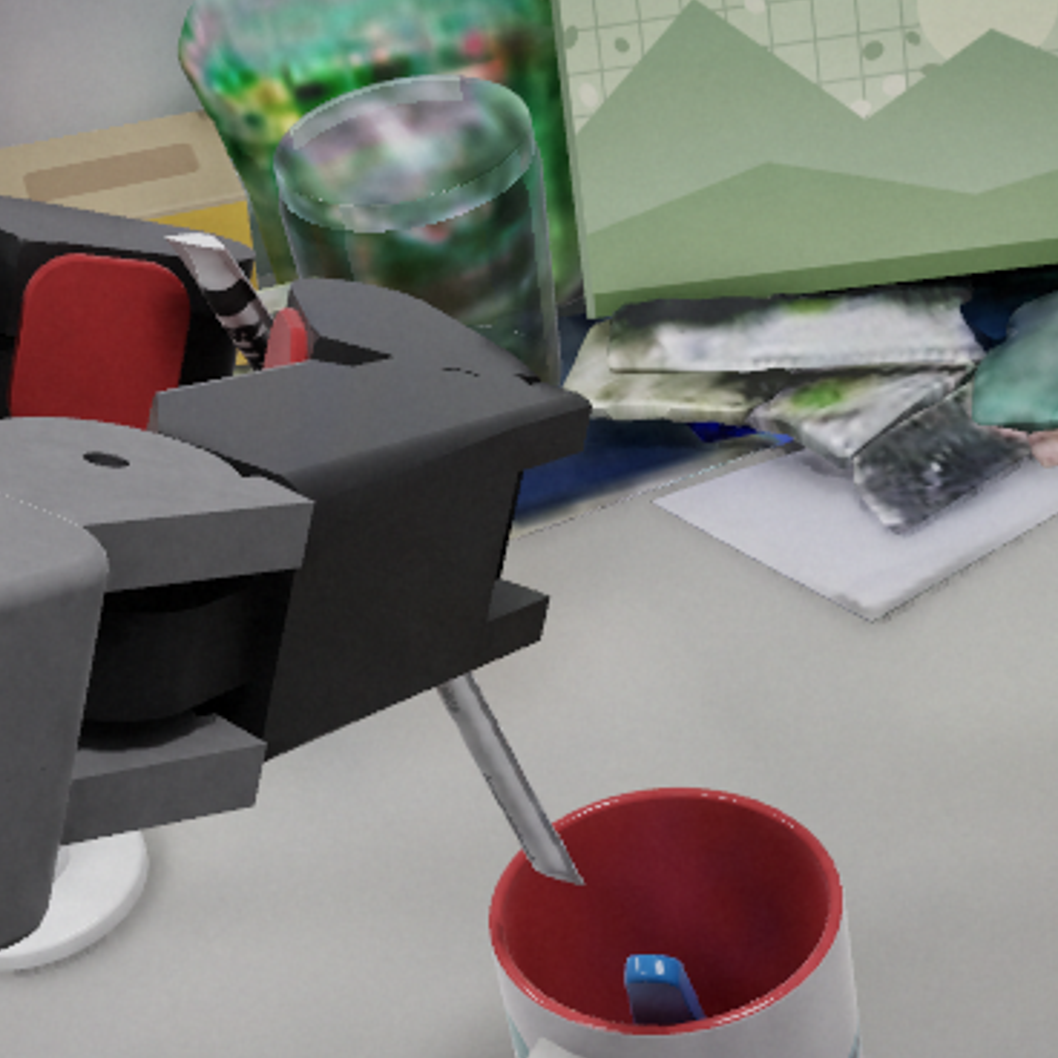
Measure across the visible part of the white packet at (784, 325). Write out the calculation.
Real size ~ 12.0 cm
Edges: (609, 331), (963, 319)
Size in the image = sqrt((963 - 609)**2 + (331 - 319)**2) = 354 px
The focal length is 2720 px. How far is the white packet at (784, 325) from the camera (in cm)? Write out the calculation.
Depth = focal length * real size / size in the image = 2720 * 12.0 / 354 = 92.2 cm
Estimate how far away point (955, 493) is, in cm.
87.8
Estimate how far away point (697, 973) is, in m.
0.684
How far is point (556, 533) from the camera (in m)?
0.915
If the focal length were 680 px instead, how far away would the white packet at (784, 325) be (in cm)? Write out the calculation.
Depth = focal length * real size / size in the image = 680 * 12.0 / 354 = 23.1 cm
